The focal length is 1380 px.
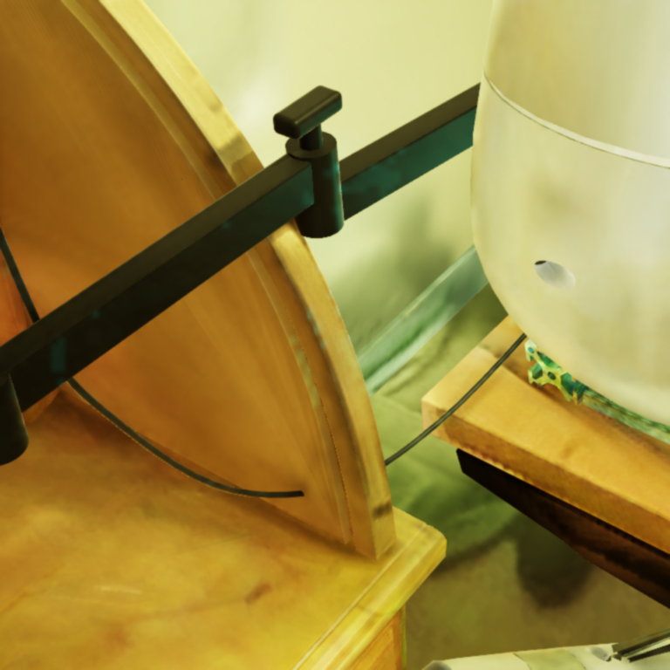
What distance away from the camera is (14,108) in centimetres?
77.9

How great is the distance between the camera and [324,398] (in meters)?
0.747

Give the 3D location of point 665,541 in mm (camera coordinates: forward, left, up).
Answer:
(853, -204, -127)

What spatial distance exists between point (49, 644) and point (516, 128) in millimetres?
532

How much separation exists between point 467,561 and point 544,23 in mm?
1521

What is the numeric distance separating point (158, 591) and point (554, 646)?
98.7cm

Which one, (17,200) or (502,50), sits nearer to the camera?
(502,50)

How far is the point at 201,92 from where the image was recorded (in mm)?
692

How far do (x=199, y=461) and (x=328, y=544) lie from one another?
0.105m

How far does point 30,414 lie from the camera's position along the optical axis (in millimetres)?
905

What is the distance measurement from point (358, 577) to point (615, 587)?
3.357 ft

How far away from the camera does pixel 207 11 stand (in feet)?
4.678

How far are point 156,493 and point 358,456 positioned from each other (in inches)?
6.27

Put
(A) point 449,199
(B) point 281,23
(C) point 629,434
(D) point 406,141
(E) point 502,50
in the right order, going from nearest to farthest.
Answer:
(E) point 502,50
(D) point 406,141
(C) point 629,434
(B) point 281,23
(A) point 449,199

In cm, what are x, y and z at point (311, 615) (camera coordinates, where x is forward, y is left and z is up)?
(77.9, 1.3, -15.8)

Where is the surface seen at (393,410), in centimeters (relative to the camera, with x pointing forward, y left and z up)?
(200.8, -8.6, -11.0)

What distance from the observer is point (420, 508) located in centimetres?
186.3

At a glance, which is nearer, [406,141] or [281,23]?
[406,141]

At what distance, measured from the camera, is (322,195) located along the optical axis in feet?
2.281

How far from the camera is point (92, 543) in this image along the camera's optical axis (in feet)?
2.716

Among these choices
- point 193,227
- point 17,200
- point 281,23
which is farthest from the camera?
point 281,23

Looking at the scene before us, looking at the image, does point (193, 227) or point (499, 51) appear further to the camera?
point (193, 227)

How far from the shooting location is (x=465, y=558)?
179.3 cm
